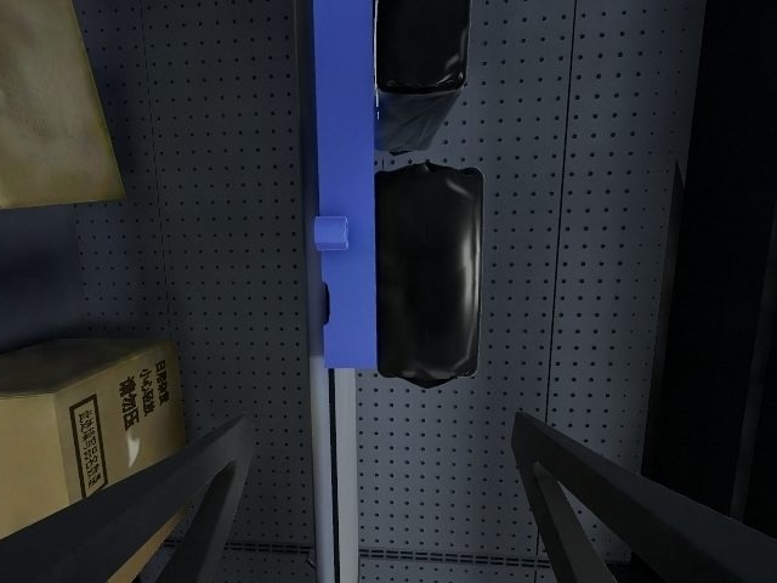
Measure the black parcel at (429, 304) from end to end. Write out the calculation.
Actual span ~ 12.5 cm
Endpoints: (429, 162), (429, 388)
Apparent span = 388 - 162 = 226 px
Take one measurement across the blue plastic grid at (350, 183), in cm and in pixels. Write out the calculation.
Actual span ~ 2.9 cm
Endpoints: (319, 184), (373, 183)
Apparent span = sqrt((373 - 319)**2 + (184 - 183)**2) = 54 px
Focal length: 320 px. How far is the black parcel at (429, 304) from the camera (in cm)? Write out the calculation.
Depth = focal length * actual span / apparent span = 320 * 12.5 / 226 = 17.7 cm
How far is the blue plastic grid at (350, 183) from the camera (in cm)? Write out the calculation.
Depth = focal length * actual span / apparent span = 320 * 2.9 / 54 = 17.2 cm
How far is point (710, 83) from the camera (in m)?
0.401
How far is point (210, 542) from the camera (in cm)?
8.6
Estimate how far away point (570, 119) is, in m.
0.435
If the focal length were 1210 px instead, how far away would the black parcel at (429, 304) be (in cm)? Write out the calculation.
Depth = focal length * actual span / apparent span = 1210 * 12.5 / 226 = 66.9 cm
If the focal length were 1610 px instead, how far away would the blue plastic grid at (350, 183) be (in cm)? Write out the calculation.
Depth = focal length * actual span / apparent span = 1610 * 2.9 / 54 = 86.5 cm
